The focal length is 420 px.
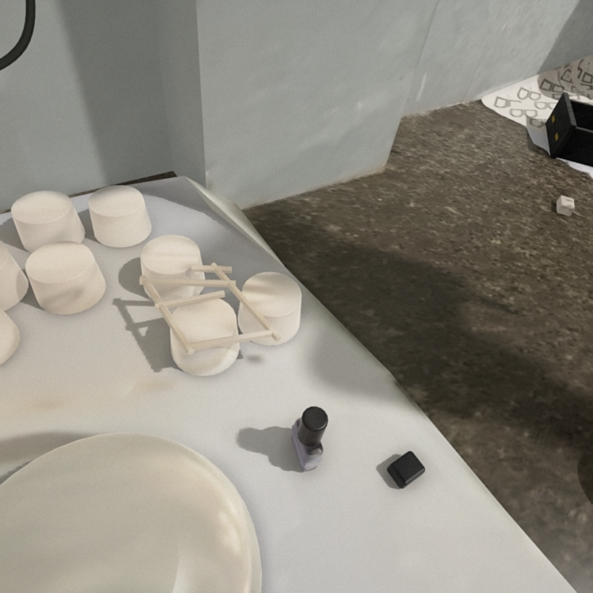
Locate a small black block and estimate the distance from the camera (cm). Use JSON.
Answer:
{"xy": [402, 468], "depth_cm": 26.7}

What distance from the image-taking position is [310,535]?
0.246 metres

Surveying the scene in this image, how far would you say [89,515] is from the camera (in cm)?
18.2

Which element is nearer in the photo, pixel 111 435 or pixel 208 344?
pixel 111 435

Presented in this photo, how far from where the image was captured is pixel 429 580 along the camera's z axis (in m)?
0.238

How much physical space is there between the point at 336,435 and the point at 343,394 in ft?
0.107

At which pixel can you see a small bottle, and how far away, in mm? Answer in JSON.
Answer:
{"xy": [306, 451], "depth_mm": 249}

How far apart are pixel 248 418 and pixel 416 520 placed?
4.90 inches

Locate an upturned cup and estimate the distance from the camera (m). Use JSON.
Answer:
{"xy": [109, 215], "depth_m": 0.358}

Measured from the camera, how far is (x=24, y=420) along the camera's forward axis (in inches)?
10.64

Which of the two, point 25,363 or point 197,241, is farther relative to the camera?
point 197,241

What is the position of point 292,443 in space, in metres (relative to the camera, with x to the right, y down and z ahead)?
(-0.002, 0.098, 0.276)

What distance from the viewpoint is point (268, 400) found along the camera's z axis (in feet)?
0.983

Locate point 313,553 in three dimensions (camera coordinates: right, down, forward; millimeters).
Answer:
(10, 148, 240)

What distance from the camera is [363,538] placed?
0.248 metres

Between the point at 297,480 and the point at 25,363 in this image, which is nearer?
the point at 297,480

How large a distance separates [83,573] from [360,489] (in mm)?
162

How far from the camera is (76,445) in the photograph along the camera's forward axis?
0.217 meters

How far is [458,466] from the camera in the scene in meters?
0.283

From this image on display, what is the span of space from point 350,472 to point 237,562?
10.0cm
